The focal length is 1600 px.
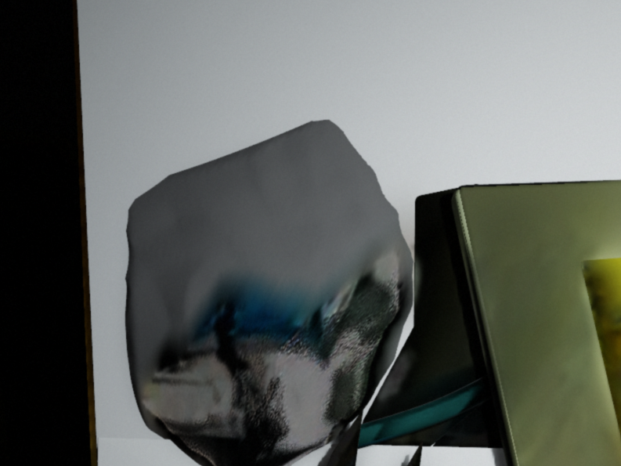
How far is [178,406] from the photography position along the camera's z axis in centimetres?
40.4

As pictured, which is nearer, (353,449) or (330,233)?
(353,449)

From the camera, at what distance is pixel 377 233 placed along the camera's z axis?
16.91 inches

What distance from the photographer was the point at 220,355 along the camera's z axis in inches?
15.99

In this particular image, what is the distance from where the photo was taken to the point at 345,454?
15.74 inches

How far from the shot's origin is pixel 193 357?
0.406m

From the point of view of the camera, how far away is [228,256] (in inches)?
16.53

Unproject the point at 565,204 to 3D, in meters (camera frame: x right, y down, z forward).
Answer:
(0.068, -0.008, 0.428)

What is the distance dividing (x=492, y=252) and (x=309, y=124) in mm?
63

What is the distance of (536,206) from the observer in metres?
0.427

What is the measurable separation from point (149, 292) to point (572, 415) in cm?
11.3

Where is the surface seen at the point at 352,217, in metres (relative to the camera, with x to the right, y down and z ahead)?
(0.011, -0.004, 0.431)

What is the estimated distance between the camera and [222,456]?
15.77 inches

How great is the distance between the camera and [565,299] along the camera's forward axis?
1.369 ft

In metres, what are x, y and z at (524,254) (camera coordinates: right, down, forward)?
(0.056, 0.006, 0.421)

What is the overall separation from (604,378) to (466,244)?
0.050 metres

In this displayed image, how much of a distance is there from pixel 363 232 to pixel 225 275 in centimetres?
4.0

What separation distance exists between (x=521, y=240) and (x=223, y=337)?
0.271 ft

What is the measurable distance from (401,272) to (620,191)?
0.206 feet
